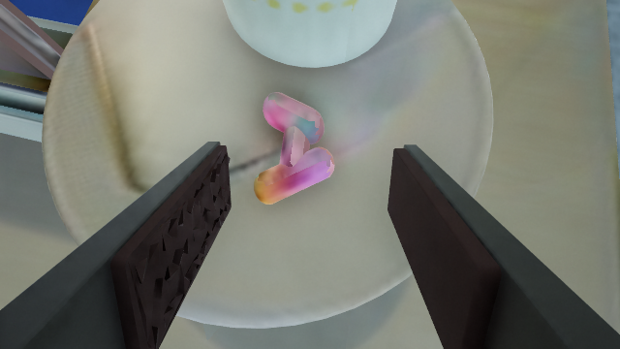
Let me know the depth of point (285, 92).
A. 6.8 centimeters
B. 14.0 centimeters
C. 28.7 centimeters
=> B. 14.0 centimeters
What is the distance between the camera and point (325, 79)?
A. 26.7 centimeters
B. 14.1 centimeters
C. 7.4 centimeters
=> B. 14.1 centimeters
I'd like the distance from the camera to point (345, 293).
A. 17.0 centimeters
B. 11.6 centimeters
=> B. 11.6 centimeters
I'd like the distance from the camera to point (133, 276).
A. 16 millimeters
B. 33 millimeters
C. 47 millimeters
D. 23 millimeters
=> C. 47 millimeters
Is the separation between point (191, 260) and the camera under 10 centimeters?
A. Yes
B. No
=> A. Yes
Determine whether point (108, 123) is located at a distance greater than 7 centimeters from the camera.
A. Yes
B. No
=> A. Yes
